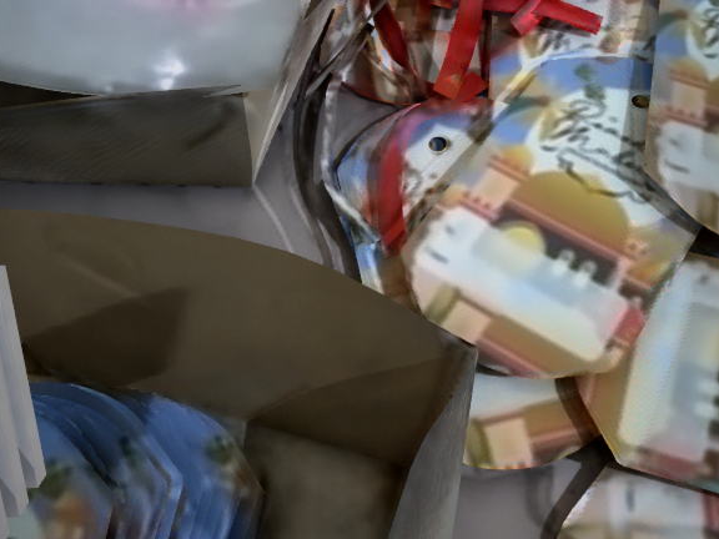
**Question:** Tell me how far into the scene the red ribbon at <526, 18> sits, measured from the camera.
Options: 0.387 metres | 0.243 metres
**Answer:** 0.243 metres

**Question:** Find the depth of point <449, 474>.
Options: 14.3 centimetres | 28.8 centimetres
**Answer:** 14.3 centimetres

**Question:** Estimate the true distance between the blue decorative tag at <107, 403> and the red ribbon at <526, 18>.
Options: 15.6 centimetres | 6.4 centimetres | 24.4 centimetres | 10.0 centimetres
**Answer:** 15.6 centimetres

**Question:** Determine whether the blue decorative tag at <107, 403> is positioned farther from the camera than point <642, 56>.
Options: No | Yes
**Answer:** No

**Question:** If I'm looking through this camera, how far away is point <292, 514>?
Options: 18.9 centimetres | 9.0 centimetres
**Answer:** 18.9 centimetres

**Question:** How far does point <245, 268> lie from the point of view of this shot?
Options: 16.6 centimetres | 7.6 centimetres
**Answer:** 16.6 centimetres

